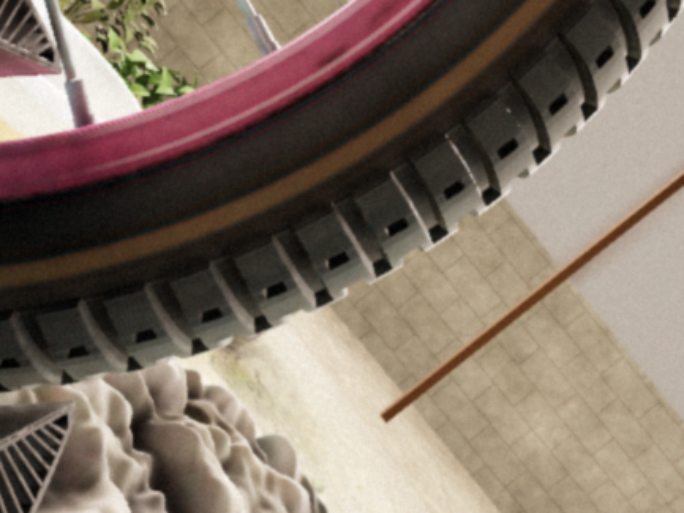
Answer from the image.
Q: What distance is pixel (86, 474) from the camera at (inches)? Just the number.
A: 11
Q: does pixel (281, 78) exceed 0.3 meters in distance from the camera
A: no
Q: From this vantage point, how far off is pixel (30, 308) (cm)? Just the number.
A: 15
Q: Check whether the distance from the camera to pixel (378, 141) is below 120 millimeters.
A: no
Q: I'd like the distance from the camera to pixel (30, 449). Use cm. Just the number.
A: 16
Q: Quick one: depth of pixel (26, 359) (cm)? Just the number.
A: 15
